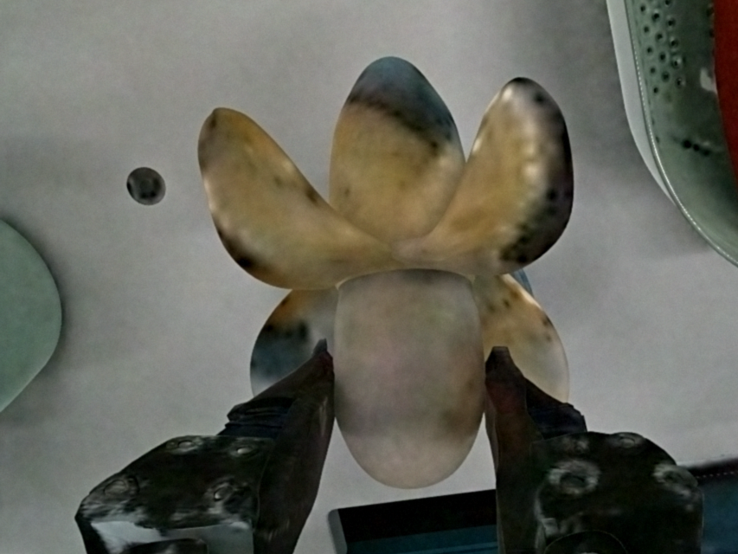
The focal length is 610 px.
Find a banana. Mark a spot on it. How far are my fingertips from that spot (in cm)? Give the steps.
Where the fingertips would meet: pixel (412, 372), depth: about 16.0 cm
Banana: pixel (390, 246), depth: about 14.4 cm
Forward = object depth - fingertip depth = 14.4 - 16.0 = -1.6 cm
Right of the fingertips: about -0.4 cm
Down from the fingertips: about -3.3 cm
Distance = sqrt(forward^2 + right^2 + down^2) = sqrt((-1.6)^2 + (-0.4)^2 + (-3.3)^2) = 3.7 cm
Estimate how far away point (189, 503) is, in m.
0.090
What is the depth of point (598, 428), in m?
0.355
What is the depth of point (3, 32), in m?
0.293
